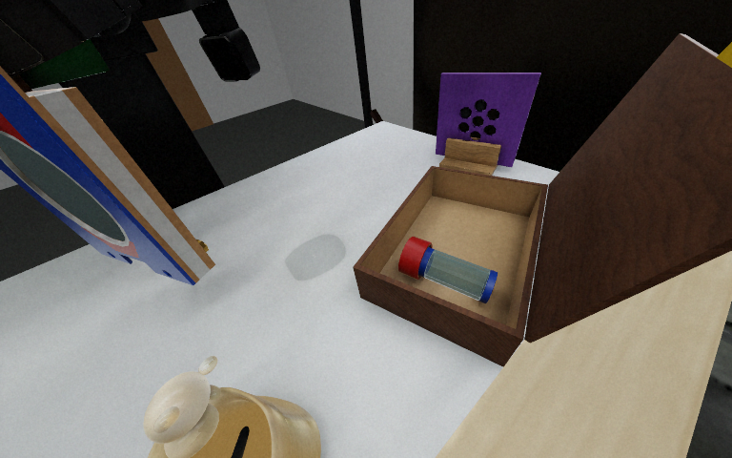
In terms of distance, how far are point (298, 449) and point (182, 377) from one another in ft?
0.24

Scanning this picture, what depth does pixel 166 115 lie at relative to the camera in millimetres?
540

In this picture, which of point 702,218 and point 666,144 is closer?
point 702,218

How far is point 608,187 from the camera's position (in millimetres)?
153

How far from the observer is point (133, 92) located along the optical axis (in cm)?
49.3

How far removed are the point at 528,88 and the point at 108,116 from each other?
0.74 meters

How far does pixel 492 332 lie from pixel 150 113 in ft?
2.39

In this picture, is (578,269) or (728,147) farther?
(578,269)

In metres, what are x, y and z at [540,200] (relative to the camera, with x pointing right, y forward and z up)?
(0.181, 0.252, 0.029)

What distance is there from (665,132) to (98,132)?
0.32 m

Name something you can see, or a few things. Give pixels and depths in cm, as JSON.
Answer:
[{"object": "vial", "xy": [437, 262], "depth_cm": 22.7}, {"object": "cap", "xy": [410, 268], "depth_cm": 23.3}, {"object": "wooden-framed board", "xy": [74, 150], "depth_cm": 13.6}]

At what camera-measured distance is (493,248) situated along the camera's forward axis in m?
0.27

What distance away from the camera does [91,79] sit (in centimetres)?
45.3

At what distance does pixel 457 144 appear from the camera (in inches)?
15.76

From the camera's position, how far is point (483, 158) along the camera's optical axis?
15.35 inches

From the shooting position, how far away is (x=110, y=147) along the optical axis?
14.9 cm

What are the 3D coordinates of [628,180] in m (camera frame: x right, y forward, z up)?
(0.148, 0.138, 0.027)

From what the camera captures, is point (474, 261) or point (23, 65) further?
point (474, 261)
